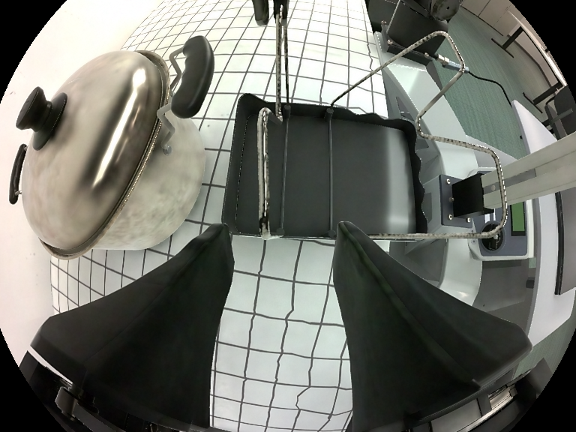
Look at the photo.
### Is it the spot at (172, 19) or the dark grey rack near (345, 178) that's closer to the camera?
the dark grey rack near (345, 178)

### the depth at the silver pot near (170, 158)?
6.3 inches

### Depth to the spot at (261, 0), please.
2.5 inches

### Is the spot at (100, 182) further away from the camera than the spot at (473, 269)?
no

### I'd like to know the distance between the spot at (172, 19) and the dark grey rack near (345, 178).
22.5 inches

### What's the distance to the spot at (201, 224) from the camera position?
9.4 inches

